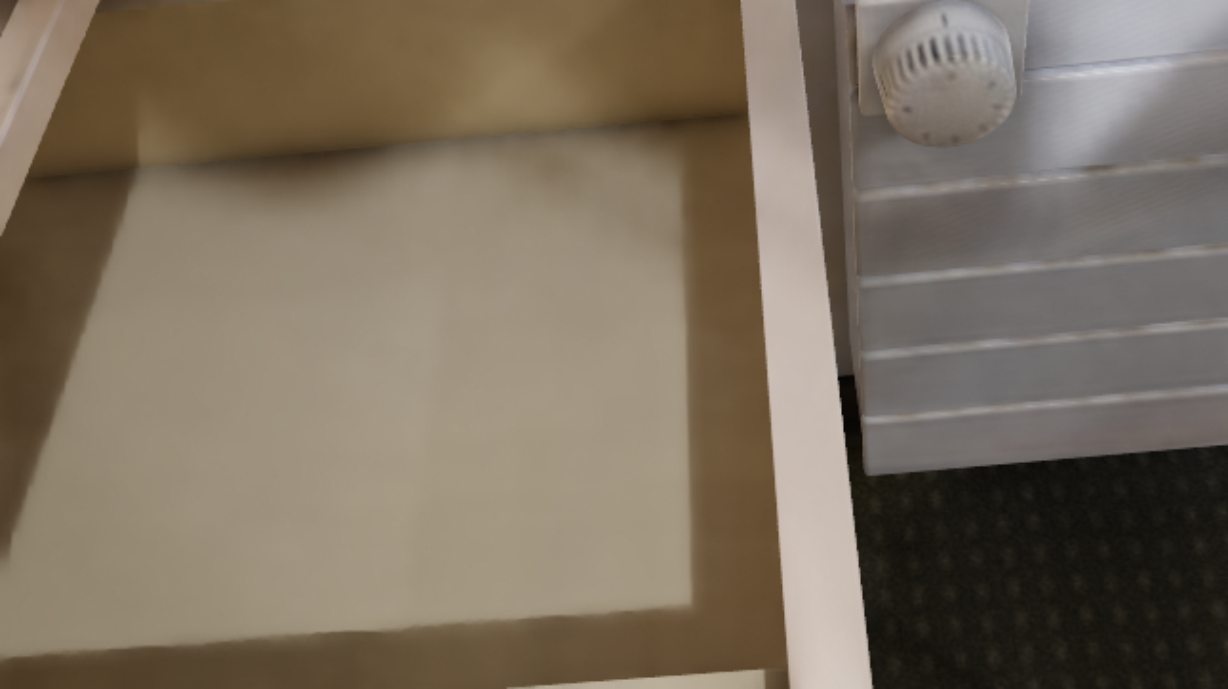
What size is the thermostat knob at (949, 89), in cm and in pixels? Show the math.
Real span: about 6.7 cm
Opposite edges: (928, 4), (963, 144)
Apparent span = sqrt((963 - 928)^2 + (144 - 4)^2) = 144 px
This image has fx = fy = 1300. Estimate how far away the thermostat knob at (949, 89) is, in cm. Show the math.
Depth = focal length * real span / apparent span = 1300 * 6.7 / 144 = 60.5 cm
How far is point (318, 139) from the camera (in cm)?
63.1
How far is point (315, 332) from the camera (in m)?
0.565
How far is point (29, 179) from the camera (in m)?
0.642
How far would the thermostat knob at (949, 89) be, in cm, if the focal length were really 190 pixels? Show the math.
Depth = focal length * real span / apparent span = 190 * 6.7 / 144 = 8.8 cm
